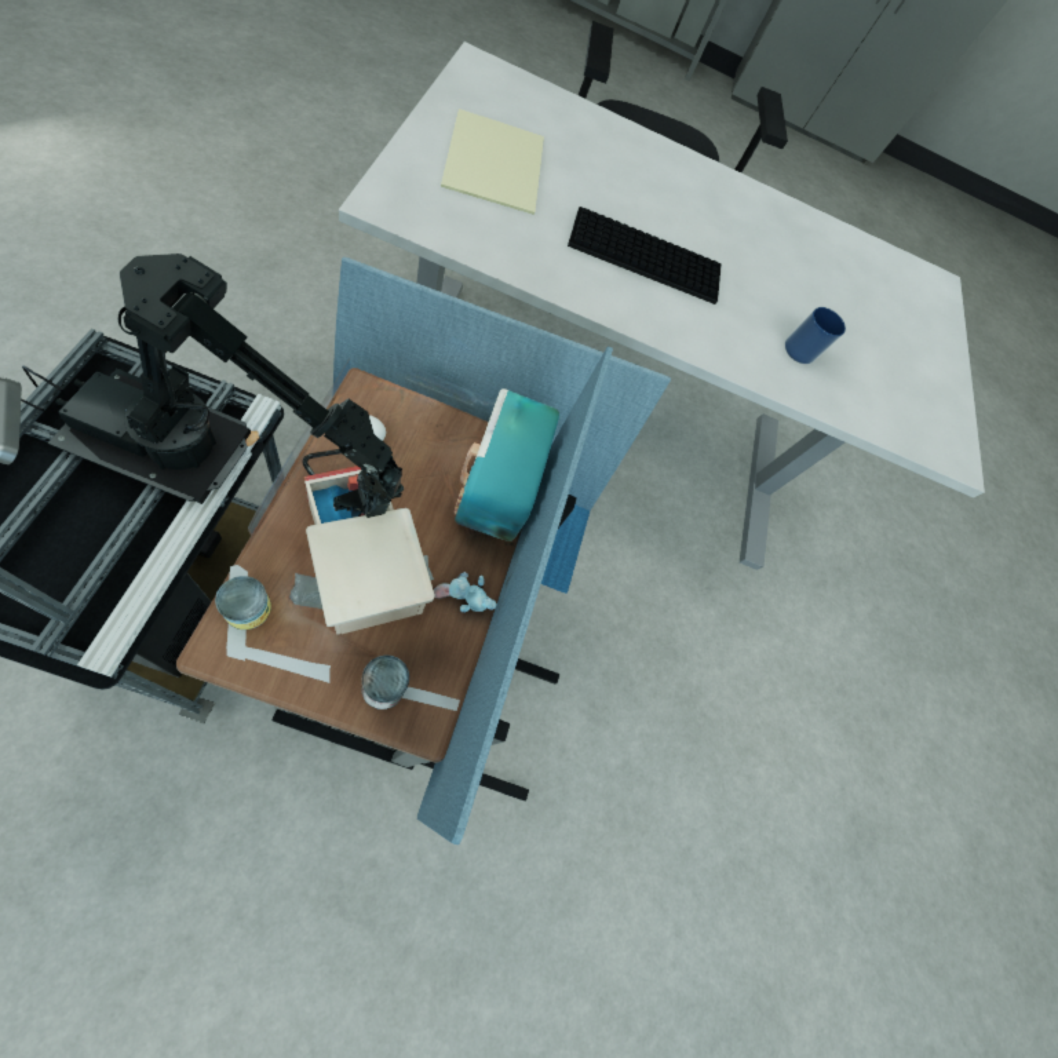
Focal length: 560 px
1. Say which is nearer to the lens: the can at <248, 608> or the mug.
can
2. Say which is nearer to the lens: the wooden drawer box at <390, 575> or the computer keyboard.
wooden drawer box
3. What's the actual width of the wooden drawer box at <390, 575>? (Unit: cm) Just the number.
14.9
